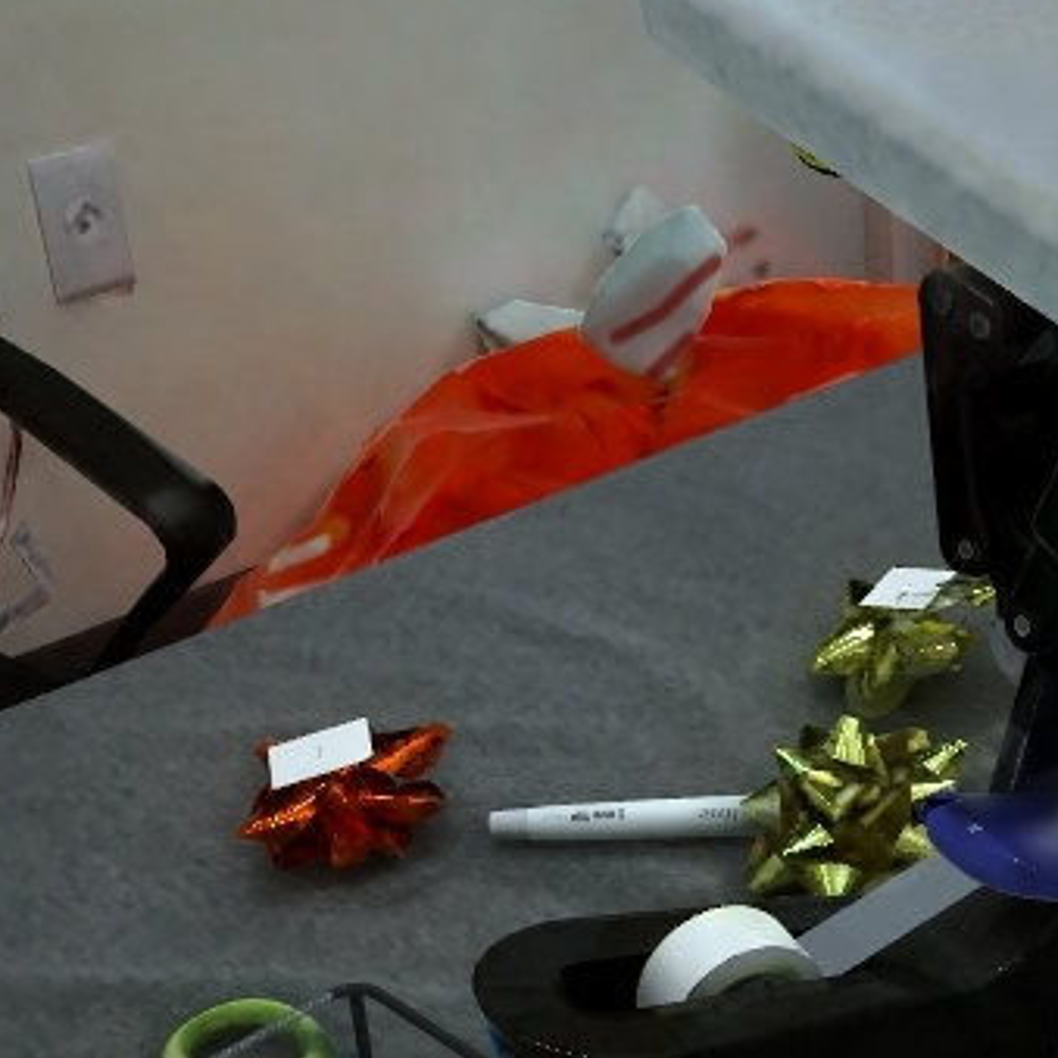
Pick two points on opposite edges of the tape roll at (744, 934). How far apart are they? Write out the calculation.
Physical span ≈ 3.6 cm
Opposite edges: (649, 959), (801, 946)
Apparent span = √((801 - 649)² + (959 - 946)²) = 153 px
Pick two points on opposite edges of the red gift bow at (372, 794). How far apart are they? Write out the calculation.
Physical span ≈ 5.4 cm
Opposite edges: (259, 794), (445, 794)
Apparent span = 445 - 259 = 186 px
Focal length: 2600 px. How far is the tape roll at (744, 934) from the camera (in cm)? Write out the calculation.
Distance = focal length · physical span / apparent span = 2600 · 3.6 / 153 = 61.2 cm
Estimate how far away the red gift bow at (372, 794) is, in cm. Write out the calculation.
Distance = focal length · physical span / apparent span = 2600 · 5.4 / 186 = 75.5 cm
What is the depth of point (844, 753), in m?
0.73
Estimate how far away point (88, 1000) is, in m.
0.72
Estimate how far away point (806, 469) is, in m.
0.97
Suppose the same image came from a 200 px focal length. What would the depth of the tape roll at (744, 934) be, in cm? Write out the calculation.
Distance = focal length · physical span / apparent span = 200 · 3.6 / 153 = 4.7 cm
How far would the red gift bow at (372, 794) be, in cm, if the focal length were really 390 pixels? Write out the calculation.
Distance = focal length · physical span / apparent span = 390 · 5.4 / 186 = 11.3 cm
